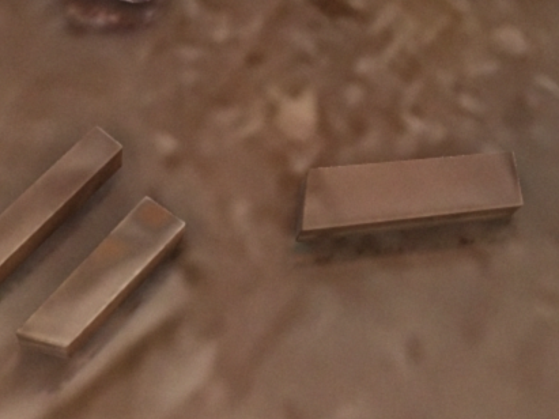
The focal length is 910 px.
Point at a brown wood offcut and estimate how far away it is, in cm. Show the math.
Pixel: (493, 192)
Endpoints: (299, 206), (519, 181)
Span in the image = sqrt((519 - 299)^2 + (206 - 181)^2) = 221 px
Actual span ≈ 5.2 cm
Depth = focal length * actual span / span in the image = 910 * 5.2 / 221 = 21.4 cm
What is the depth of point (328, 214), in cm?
19.9
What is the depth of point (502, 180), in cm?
20.8
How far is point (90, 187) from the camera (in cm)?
19.5
